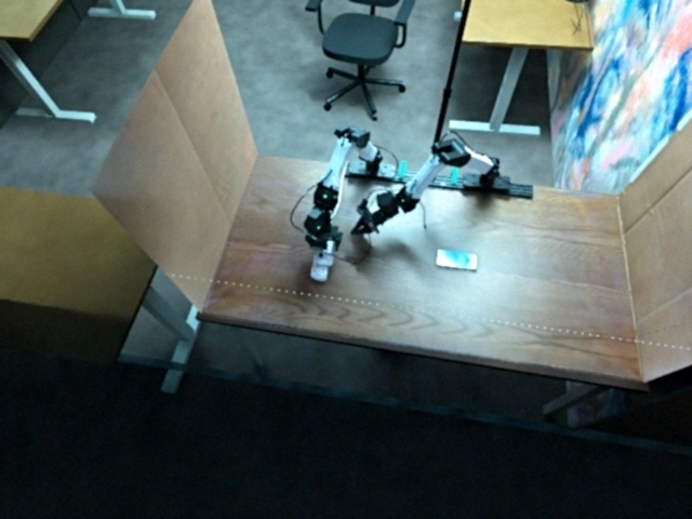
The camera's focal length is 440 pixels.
Input: The surface at (488, 151) — depth?
A. 10 ft B. 6 ft
Output: A
Input: The surface at (623, 27) is how far from the camera?
A. 72 ft B. 15 ft C. 7 ft D. 33 ft
Output: C
Input: Tell me how far into the scene the surface at (554, 482) sits, measured from the camera.
A. 4 ft B. 7 ft
Output: B
